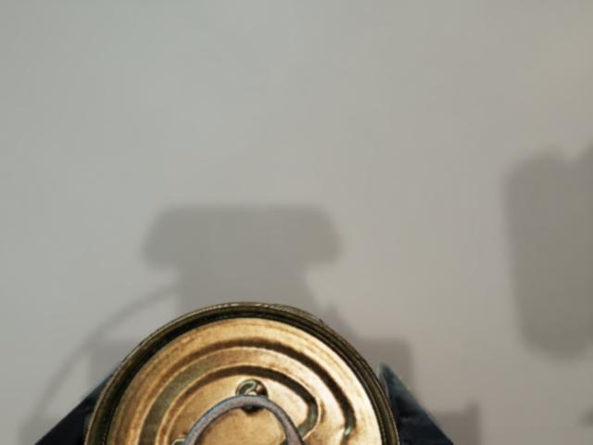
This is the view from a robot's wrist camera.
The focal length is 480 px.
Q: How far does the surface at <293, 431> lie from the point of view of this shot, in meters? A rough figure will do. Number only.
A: 0.08
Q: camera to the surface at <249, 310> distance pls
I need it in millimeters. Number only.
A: 86
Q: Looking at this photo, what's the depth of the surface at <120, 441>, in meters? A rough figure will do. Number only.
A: 0.08
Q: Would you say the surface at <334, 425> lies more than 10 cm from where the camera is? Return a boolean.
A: false
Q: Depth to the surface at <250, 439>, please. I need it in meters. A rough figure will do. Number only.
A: 0.08
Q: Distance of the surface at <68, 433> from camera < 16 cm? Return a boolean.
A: true
